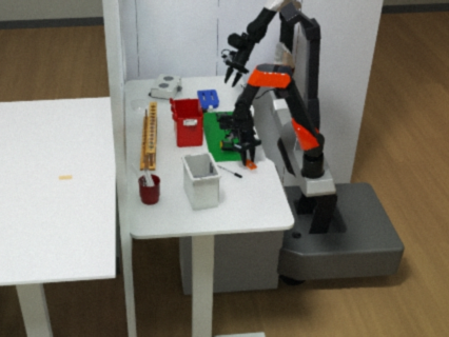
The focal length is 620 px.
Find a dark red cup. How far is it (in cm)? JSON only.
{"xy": [152, 198], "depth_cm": 226.2}
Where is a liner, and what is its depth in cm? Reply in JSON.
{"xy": [202, 195], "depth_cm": 222.2}
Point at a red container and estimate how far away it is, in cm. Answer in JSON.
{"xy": [187, 135], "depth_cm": 256.9}
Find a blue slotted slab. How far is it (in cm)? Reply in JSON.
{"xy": [215, 100], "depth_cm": 289.2}
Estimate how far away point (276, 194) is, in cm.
233.4
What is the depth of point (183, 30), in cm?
298.9
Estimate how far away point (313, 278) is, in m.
2.861
